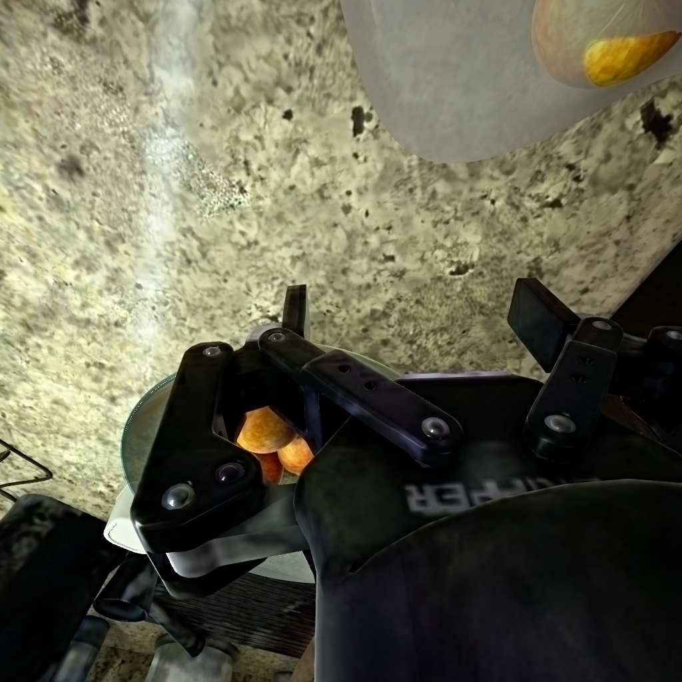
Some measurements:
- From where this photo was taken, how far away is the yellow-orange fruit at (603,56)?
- ~7.2 inches
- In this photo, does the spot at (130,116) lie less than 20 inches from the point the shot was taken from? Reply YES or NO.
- YES
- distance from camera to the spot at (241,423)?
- ~4.7 inches
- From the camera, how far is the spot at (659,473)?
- ~3.0 inches
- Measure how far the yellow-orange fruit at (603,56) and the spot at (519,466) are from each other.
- ~8.3 inches
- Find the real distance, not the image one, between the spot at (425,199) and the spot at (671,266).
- ~53.8 inches
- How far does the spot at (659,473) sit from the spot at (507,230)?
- ~9.7 inches
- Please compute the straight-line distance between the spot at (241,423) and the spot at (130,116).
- ~10.0 inches
